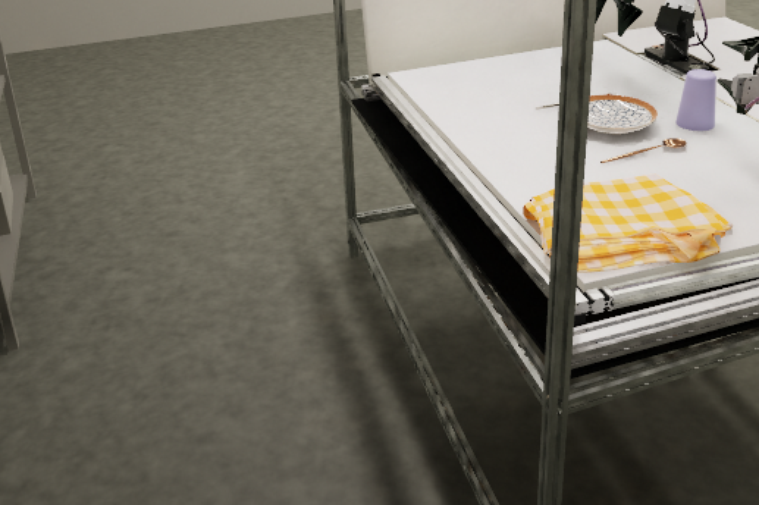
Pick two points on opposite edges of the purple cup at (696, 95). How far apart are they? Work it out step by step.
Actual span ≈ 14.0 cm
Endpoints: (694, 130), (698, 69)
Apparent span = √((698 − 694)² + (130 − 69)²) = 61 px
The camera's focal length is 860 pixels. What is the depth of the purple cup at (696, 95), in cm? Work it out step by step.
Distance = focal length × actual span / apparent span = 860 × 14.0 / 61 = 197.4 cm
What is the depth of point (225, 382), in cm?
240.1
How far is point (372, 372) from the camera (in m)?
2.409
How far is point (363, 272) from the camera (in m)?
2.863
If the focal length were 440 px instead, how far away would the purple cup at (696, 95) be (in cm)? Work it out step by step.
Distance = focal length × actual span / apparent span = 440 × 14.0 / 61 = 101.0 cm
